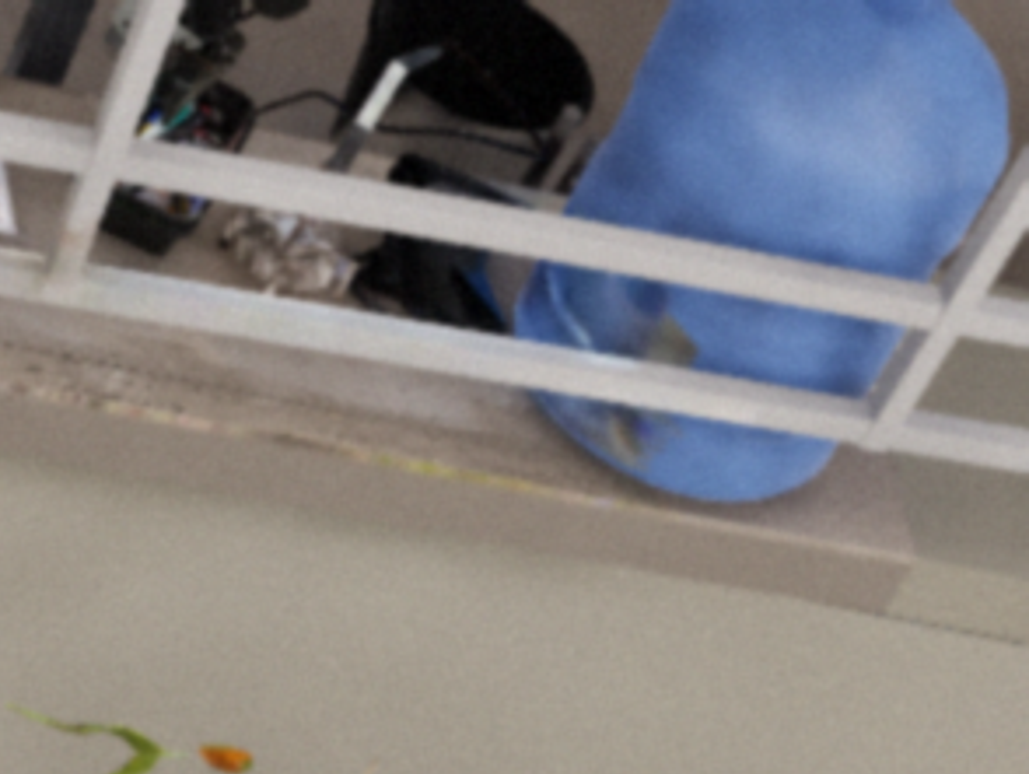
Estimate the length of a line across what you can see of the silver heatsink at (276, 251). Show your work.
True size ≈ 11.3 cm
Edges: (220, 241), (356, 267)
Apparent size = √((356 − 220)² + (267 − 241)²) = 138 px
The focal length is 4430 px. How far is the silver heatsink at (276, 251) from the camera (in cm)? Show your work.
Distance from the camera = focal length × true size ÷ apparent size = 4430 × 11.3 ÷ 138 = 362.7 cm
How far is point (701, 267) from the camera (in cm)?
333.8
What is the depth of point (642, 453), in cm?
354.7
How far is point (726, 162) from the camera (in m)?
3.374
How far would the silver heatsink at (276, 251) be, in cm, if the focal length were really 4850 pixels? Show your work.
Distance from the camera = focal length × true size ÷ apparent size = 4850 × 11.3 ÷ 138 = 397.1 cm
